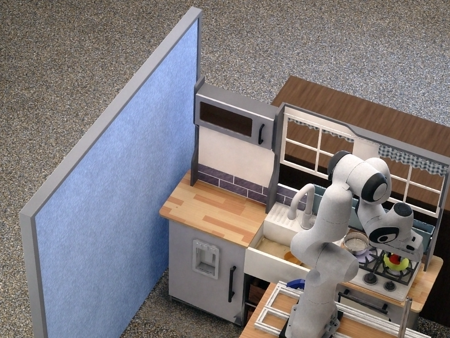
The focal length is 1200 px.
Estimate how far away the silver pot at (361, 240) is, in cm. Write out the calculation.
True size ≈ 9.7 cm
Edges: (344, 243), (369, 243)
Size in pixels = 369 - 344 = 25 px
Distance from the camera = focal length × true size / size in pixels = 1200 × 9.7 / 25 = 465.6 cm
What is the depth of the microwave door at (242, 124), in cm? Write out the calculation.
True size ≈ 32.1 cm
Edges: (195, 108), (272, 135)
Size in pixels = √((272 - 195)² + (135 - 108)²) = 82 px
Distance from the camera = focal length × true size / size in pixels = 1200 × 32.1 / 82 = 469.8 cm
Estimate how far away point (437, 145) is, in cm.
490.2
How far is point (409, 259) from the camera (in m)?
4.468
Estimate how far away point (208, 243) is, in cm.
476.8
